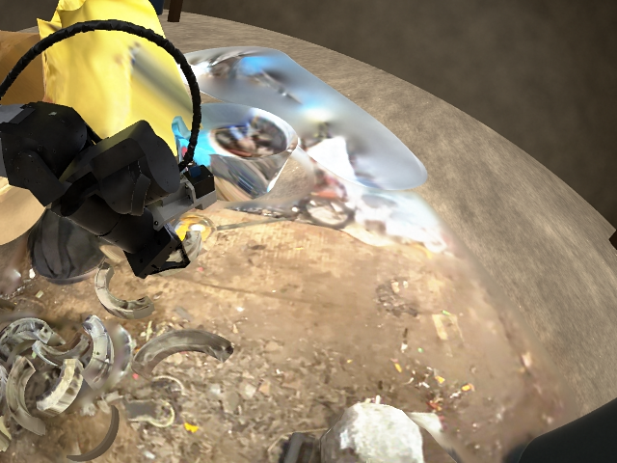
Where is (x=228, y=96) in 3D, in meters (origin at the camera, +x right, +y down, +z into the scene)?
(-0.281, -0.475, 0.960)

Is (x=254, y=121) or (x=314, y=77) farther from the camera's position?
(x=314, y=77)

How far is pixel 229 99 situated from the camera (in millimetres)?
951

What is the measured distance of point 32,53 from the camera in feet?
0.44

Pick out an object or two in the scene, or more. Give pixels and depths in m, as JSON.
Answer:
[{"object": "curved half ring", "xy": [105, 276], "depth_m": 0.410}, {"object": "pale grey sheet", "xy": [351, 152], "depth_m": 0.903}, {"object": "grey half ring", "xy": [150, 349], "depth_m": 0.357}]

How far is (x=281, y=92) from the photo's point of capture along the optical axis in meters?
0.95

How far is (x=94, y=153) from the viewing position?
0.21 metres

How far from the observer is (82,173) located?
20.2 centimetres

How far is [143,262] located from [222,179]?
0.34m

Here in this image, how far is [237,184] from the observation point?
2.048 feet

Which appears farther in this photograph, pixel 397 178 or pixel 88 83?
pixel 397 178

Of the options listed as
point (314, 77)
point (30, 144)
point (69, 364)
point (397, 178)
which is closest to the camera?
point (30, 144)

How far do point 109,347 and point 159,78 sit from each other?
51.6 cm

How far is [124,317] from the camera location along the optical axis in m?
0.39

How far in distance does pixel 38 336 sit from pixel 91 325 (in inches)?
3.76

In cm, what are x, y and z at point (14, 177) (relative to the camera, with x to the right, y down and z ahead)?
(-26.6, -4.9, 17.4)

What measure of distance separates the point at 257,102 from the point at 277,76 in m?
0.12

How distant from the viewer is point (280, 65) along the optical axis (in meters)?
0.96
